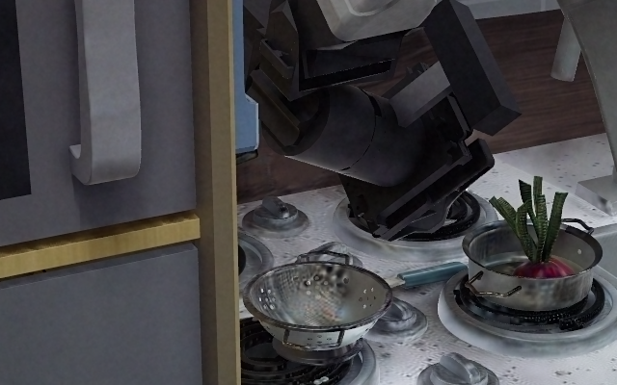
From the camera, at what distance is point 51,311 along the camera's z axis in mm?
789

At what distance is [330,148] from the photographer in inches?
36.71

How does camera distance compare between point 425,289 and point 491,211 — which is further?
point 491,211

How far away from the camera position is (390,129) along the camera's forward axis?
966mm

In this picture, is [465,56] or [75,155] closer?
[75,155]

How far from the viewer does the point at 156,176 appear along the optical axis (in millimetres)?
788

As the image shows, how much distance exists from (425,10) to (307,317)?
252 mm

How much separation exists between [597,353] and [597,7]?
40.2 cm

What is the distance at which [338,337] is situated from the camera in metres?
0.93

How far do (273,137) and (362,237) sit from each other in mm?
244

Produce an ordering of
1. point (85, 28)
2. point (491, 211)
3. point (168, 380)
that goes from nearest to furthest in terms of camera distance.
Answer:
point (85, 28), point (168, 380), point (491, 211)

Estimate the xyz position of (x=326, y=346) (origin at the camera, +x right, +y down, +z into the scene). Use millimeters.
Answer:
(11, 95, 919)

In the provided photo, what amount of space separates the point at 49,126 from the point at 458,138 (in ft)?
1.08

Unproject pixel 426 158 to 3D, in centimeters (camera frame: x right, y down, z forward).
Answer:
(7.9, -2.3, 99.2)

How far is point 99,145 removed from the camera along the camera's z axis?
2.369 feet

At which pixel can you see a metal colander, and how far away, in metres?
(308,316), 1.012 metres

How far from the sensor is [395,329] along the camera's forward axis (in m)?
1.04

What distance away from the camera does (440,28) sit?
96.5 cm

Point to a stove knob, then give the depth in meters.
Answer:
(274, 211), 1.205 meters
